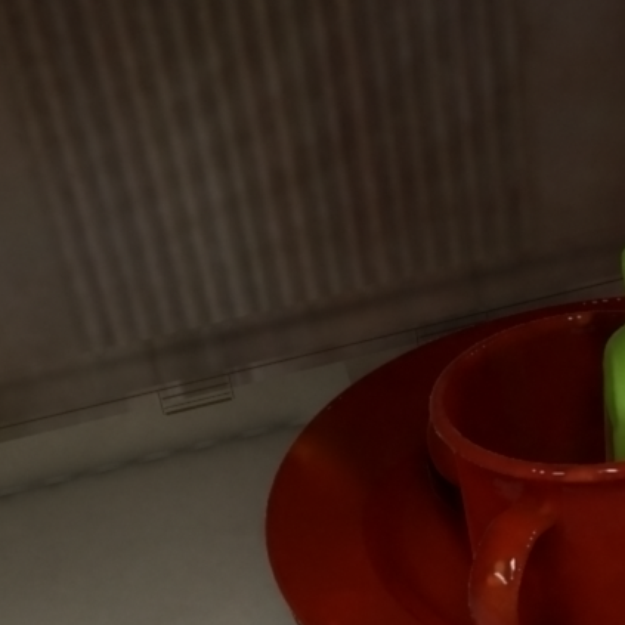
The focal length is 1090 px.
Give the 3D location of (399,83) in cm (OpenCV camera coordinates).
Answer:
(3.6, -9.7, 47.6)

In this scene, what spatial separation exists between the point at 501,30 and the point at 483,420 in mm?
193

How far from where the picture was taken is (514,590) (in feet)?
0.928

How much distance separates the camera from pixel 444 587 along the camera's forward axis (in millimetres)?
377

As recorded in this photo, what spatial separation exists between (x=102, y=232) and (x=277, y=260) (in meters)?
0.079

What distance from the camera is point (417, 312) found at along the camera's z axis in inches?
20.26

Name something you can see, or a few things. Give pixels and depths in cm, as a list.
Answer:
- red mug (591, 572): 30.6 cm

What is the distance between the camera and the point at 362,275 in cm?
50.6

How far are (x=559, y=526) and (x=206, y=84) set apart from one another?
0.813ft

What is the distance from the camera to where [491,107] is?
19.19 inches

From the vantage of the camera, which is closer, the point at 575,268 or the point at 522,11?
the point at 522,11

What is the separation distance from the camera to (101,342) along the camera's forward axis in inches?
19.45

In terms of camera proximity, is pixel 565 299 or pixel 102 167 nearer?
pixel 102 167

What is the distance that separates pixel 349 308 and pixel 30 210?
152 mm

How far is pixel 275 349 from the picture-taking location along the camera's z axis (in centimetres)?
50.8

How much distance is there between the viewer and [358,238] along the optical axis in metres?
0.499

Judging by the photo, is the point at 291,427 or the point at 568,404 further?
the point at 291,427

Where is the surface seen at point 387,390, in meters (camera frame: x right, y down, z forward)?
(0.032, 0.034, 0.469)
